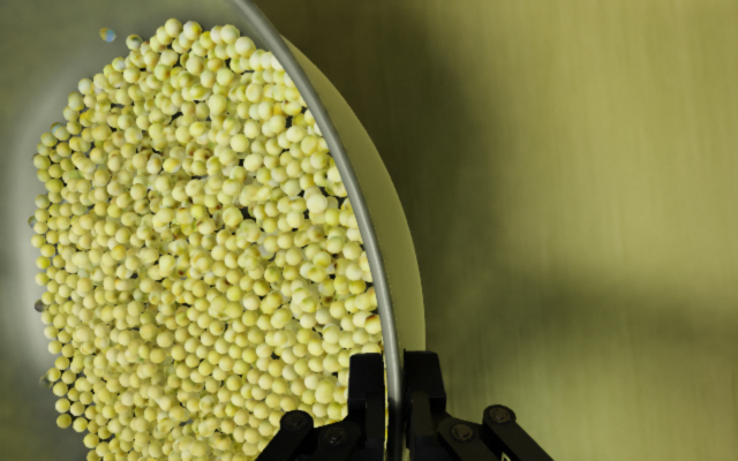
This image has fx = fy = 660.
The depth of the point at x=106, y=296 is 30.2 centimetres.
The real-world distance between the point at x=319, y=125 and the point at x=388, y=383 is approximately 6.3 centimetres.
In camera coordinates, the point at x=63, y=369 has a depth of 33.1 centimetres.
The scene depth at the point at x=319, y=125 is 15.5 centimetres.
Taking depth into account, the point at x=80, y=1 and the point at x=63, y=369 are 18.0 centimetres apart.
The real-world distance between the point at x=76, y=347 and the point at x=106, y=296 is approximately 4.7 centimetres.
Between the point at x=388, y=383 and the point at x=80, y=1, the one lying at greater depth is the point at x=80, y=1.
The depth of the point at x=224, y=69 is 25.2 centimetres.
